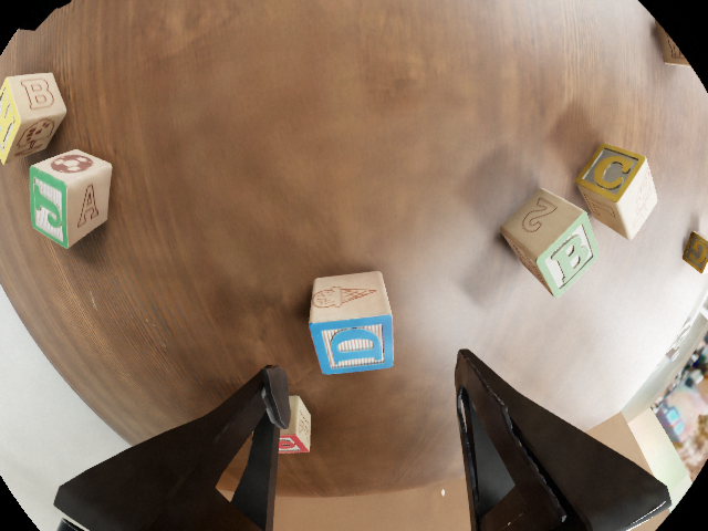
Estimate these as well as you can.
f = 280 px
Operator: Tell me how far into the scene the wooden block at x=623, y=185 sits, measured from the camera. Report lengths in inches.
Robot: Roughly 3.0 inches
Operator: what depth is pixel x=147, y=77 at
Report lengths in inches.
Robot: Roughly 2.9 inches
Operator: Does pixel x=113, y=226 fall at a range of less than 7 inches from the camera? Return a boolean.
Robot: True
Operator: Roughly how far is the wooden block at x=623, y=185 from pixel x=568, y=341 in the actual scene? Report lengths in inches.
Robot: Roughly 5.3 inches
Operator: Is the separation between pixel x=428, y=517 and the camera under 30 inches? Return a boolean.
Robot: True
